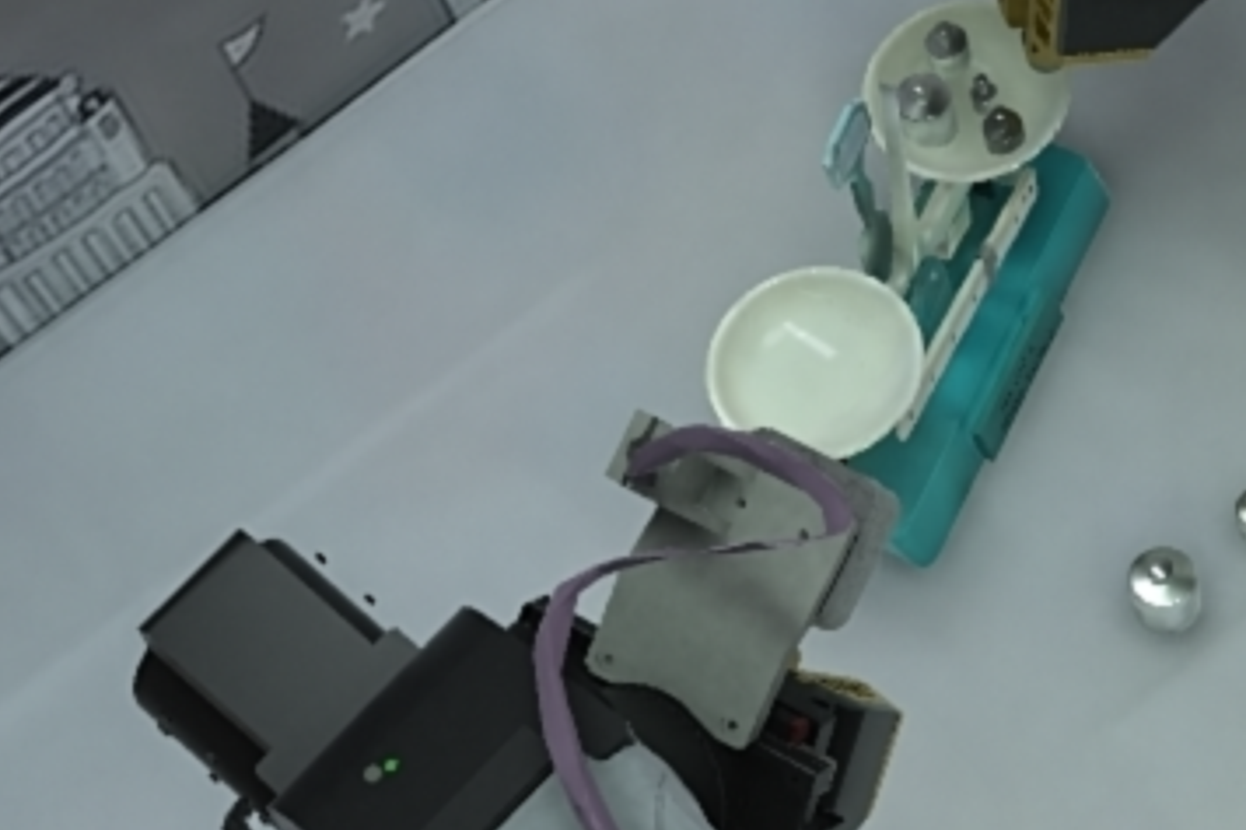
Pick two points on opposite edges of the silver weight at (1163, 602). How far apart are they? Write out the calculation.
Real size ≈ 2.9 cm
Edges: (1163, 547), (1163, 633)
Apparent size = 633 - 547 = 86 px
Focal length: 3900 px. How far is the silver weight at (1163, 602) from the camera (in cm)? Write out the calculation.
Distance = focal length · real size / apparent size = 3900 · 2.9 / 86 = 131.5 cm
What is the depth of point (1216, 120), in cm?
137.8
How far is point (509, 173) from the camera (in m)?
1.418
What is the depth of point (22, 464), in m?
1.407
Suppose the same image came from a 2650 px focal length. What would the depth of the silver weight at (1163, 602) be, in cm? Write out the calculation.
Distance = focal length · real size / apparent size = 2650 · 2.9 / 86 = 89.4 cm
